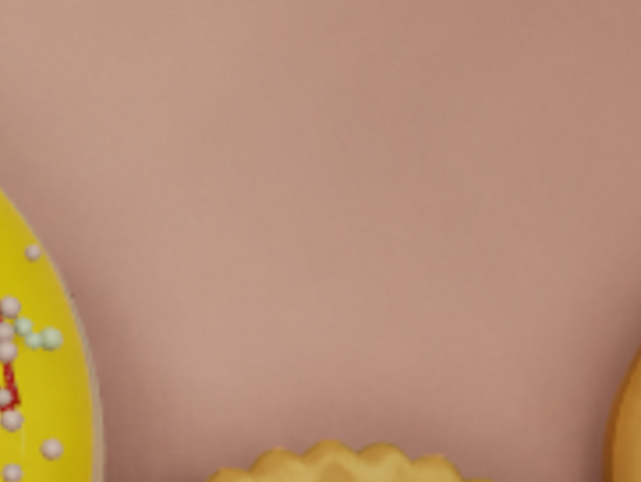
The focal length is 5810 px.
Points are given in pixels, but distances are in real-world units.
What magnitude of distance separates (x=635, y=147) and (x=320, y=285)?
0.101 ft

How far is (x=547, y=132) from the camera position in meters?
0.518

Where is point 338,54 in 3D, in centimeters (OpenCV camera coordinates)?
(0.2, -1.7, 51.7)

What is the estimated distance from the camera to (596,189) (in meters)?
0.517

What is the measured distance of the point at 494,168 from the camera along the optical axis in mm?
517

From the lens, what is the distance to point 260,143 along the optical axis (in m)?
0.515

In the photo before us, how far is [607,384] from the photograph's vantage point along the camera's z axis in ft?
1.687

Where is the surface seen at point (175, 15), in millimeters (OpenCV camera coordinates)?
(-13, -20, 517)

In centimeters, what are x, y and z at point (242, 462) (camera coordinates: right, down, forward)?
(-0.7, 1.9, 51.0)

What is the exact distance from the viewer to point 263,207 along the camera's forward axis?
20.25 inches

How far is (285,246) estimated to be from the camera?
514mm

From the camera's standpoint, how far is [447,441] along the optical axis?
512mm

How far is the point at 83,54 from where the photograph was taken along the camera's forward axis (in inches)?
20.29
